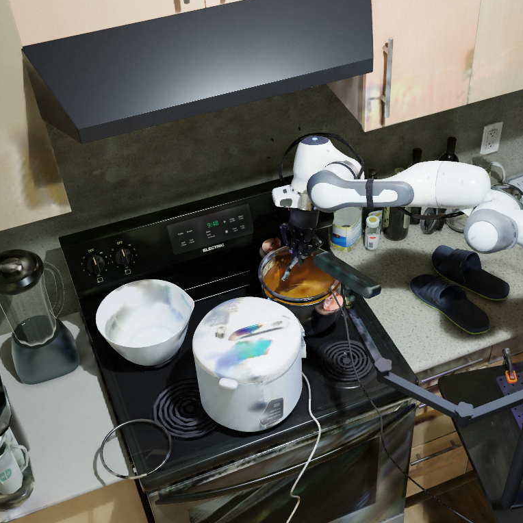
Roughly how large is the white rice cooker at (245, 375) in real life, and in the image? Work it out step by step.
Actual size ≈ 33.1 cm
Opposite edges: (243, 431), (250, 297)
Apparent size = √((250 - 243)² + (431 - 297)²) = 134 px
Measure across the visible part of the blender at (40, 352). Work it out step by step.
Actual size ≈ 17.0 cm
Opposite edges: (13, 362), (75, 341)
Apparent size = √((75 - 13)² + (362 - 341)²) = 65 px
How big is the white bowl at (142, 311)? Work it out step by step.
Actual size ≈ 24.9 cm
Opposite edges: (115, 350), (178, 286)
Apparent size = √((178 - 115)² + (350 - 286)²) = 90 px
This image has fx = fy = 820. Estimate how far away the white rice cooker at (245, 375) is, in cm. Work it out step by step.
Distance = focal length × actual size / apparent size = 820 × 33.1 / 134 = 202.6 cm
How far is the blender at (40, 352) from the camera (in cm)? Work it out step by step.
Distance = focal length × actual size / apparent size = 820 × 17.0 / 65 = 214.5 cm
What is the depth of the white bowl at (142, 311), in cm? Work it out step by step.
Distance = focal length × actual size / apparent size = 820 × 24.9 / 90 = 226.9 cm
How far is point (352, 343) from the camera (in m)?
2.276
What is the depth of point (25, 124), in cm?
166.0
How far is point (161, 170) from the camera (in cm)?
223.7
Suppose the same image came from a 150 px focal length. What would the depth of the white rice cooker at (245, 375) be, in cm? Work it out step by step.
Distance = focal length × actual size / apparent size = 150 × 33.1 / 134 = 37.1 cm
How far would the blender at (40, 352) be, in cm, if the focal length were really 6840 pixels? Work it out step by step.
Distance = focal length × actual size / apparent size = 6840 × 17.0 / 65 = 1788.9 cm
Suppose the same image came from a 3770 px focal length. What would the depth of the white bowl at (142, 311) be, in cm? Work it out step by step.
Distance = focal length × actual size / apparent size = 3770 × 24.9 / 90 = 1043.0 cm
